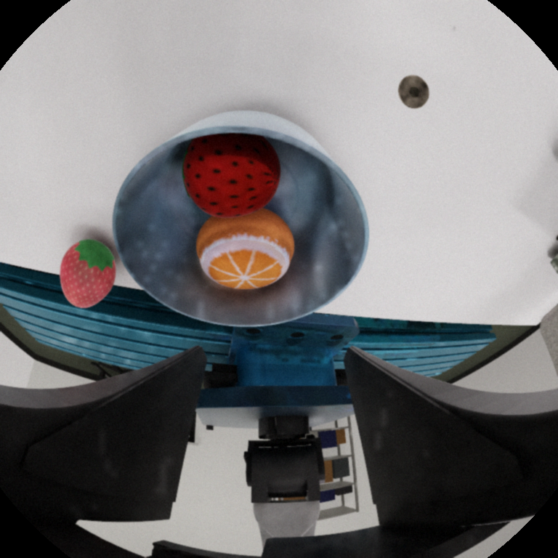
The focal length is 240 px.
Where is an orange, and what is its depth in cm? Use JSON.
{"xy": [245, 251], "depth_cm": 11.4}
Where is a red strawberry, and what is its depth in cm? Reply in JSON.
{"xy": [79, 264], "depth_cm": 12.6}
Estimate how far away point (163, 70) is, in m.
0.075
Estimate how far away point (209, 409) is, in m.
0.206
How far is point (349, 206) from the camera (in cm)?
10.1
